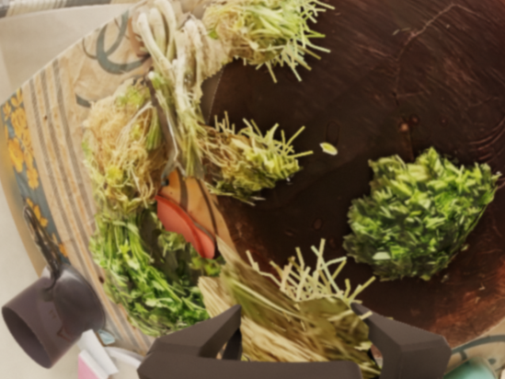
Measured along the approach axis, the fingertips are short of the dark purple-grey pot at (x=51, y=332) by 5 inches.
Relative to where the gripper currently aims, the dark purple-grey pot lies 14 inches left and 7 inches down.
